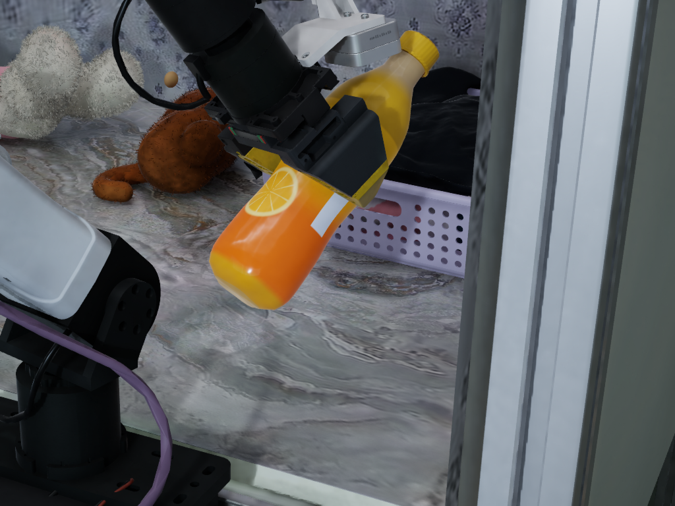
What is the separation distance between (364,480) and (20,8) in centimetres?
106.4

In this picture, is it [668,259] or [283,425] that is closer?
[668,259]

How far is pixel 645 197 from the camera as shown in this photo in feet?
2.057

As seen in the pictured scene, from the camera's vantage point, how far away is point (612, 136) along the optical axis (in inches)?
12.95

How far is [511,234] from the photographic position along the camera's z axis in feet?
1.151

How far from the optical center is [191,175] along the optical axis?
1267 millimetres

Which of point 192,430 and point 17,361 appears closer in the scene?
point 192,430

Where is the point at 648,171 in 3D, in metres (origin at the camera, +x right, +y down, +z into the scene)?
(0.156, -0.041, 0.620)

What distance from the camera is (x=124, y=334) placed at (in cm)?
74.3

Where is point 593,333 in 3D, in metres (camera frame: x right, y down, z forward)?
(0.073, 0.023, 0.352)

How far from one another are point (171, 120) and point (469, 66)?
366 millimetres

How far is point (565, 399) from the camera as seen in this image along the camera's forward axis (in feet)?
1.189

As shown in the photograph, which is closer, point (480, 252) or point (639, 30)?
point (639, 30)

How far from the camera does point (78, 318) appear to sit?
0.719 metres

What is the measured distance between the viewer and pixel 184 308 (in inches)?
41.30

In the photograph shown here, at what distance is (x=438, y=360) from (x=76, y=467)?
33.0cm

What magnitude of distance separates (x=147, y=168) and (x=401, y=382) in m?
0.450
